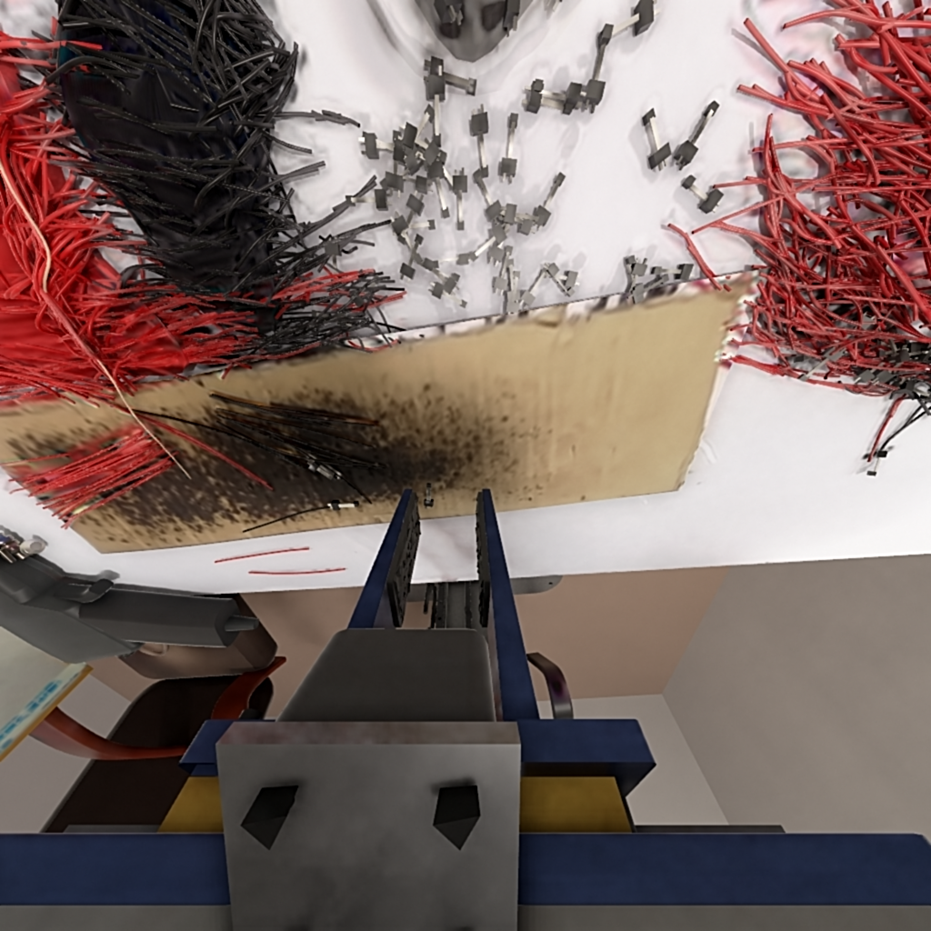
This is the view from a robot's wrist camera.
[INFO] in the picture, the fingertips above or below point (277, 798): above
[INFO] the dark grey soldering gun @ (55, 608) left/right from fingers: left: 28.7cm
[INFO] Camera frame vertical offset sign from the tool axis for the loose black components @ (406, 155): up
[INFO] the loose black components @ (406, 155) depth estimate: 10.9cm
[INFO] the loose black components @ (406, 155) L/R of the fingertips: left
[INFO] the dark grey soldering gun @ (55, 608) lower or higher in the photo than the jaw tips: lower
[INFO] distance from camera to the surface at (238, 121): 9.9cm
